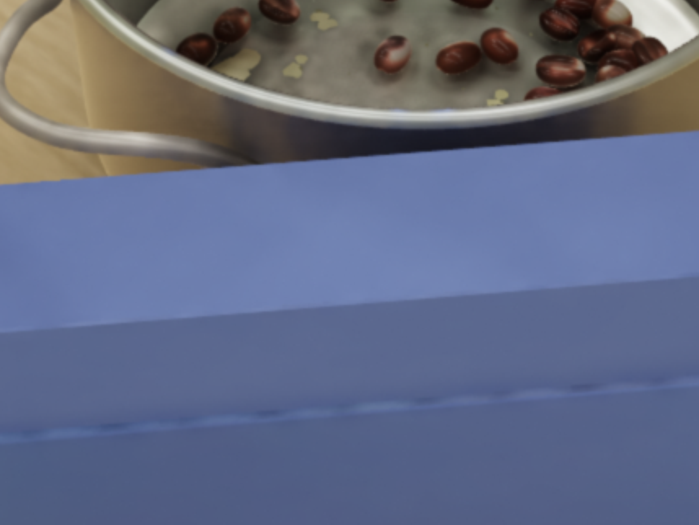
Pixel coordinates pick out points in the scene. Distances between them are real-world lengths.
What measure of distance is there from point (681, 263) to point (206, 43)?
0.14m

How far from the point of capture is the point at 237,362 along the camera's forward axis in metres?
0.35

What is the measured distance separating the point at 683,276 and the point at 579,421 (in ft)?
0.09

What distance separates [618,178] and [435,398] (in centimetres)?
3.9

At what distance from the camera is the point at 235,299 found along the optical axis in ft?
1.15

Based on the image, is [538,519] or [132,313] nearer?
[132,313]

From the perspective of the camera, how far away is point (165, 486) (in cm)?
36.9

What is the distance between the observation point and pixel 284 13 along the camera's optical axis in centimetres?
47.2

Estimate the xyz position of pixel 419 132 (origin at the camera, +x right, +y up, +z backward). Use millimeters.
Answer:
(10, 19, -382)

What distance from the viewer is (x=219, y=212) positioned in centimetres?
36.1

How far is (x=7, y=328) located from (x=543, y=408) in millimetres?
75

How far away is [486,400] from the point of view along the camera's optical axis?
1.191 ft

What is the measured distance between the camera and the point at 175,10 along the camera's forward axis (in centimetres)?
47.5

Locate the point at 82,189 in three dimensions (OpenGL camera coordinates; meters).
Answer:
(-0.037, 0.010, -0.364)

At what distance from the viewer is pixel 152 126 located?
40.6 centimetres

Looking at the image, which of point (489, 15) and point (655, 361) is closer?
point (655, 361)
